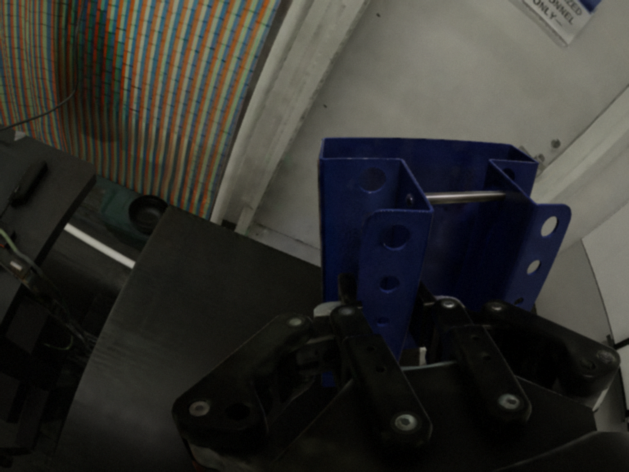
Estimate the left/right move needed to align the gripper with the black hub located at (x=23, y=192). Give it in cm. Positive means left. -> +40.9
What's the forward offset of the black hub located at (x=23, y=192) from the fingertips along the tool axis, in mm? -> 169
